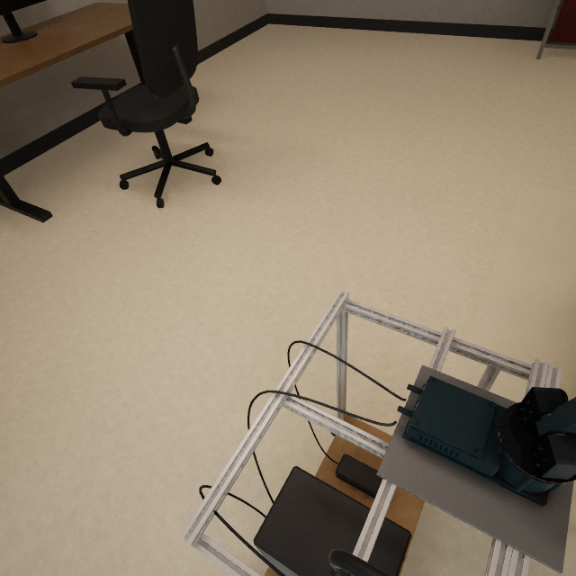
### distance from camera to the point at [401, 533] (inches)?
Looks like 28.7 inches.

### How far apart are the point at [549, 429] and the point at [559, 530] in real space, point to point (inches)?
Best guess: 6.1 inches.

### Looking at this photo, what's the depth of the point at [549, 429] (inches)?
Around 18.0 inches.

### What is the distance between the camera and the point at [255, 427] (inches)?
Maybe 25.1 inches.

